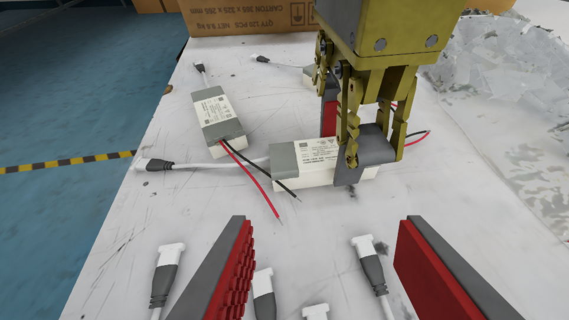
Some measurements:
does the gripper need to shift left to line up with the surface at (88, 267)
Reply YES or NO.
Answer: YES
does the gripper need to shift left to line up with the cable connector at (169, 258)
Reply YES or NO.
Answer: YES
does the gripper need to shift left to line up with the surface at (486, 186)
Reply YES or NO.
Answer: NO
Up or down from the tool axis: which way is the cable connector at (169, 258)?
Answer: down
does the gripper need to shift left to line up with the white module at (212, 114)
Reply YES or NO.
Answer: YES
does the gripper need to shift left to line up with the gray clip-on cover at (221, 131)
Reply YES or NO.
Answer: YES
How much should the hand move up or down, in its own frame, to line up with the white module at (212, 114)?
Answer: up by 21 mm
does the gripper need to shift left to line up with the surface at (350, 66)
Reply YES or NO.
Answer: NO
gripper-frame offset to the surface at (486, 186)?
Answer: right by 173 mm; down by 42 mm; forward by 118 mm
